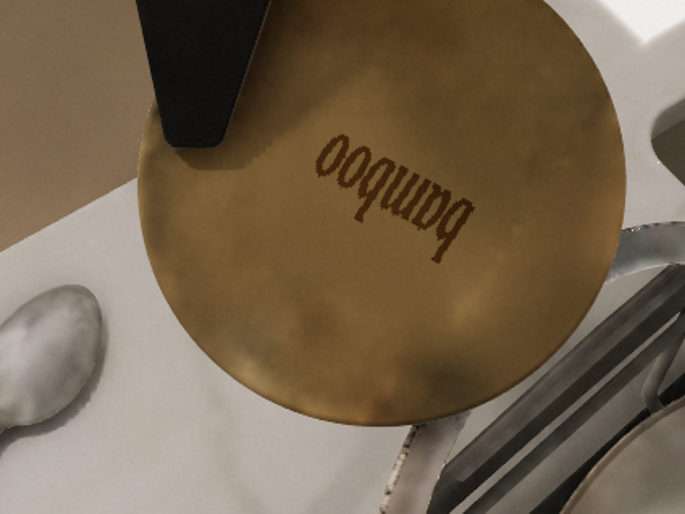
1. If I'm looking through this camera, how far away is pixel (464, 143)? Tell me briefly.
Around 27.2 cm.
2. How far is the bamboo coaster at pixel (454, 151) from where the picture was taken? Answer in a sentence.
That's 27.2 cm.
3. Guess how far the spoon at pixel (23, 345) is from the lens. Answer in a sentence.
I'd say 45.4 cm.
